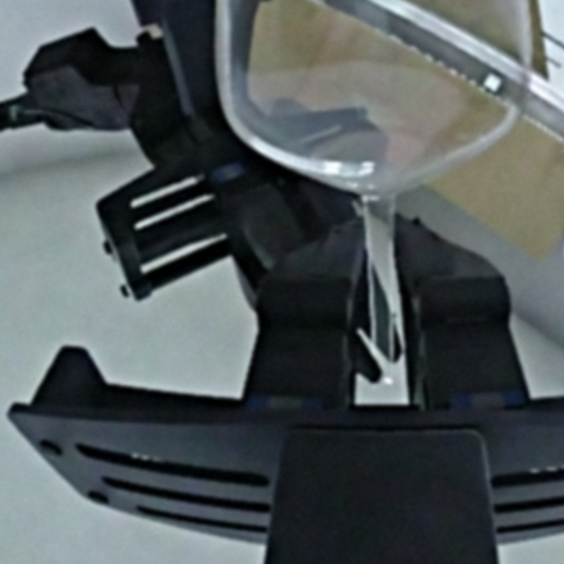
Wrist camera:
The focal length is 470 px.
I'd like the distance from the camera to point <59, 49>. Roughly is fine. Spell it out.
twenty-seven centimetres
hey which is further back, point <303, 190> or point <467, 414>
point <303, 190>
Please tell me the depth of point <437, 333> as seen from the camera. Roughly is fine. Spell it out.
nine centimetres
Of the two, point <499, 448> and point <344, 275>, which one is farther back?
point <344, 275>
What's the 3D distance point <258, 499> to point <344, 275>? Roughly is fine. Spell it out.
five centimetres
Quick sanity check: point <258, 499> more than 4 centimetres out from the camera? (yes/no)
yes
